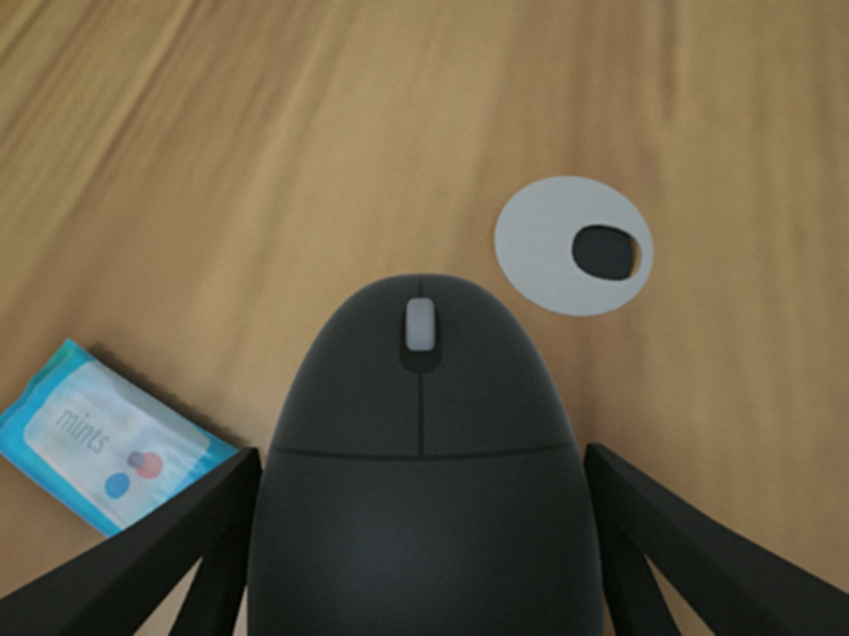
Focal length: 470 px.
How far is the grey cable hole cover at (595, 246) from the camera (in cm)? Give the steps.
Physical size ≈ 6.8 cm
Endpoints: (495, 246), (652, 246)
Size in the image = 652 - 495 = 157 px
Distance from the camera = focal length · physical size / size in the image = 470 · 6.8 / 157 = 20.4 cm
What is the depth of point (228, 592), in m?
0.088
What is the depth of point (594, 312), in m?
0.193
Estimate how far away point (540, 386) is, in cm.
9.8
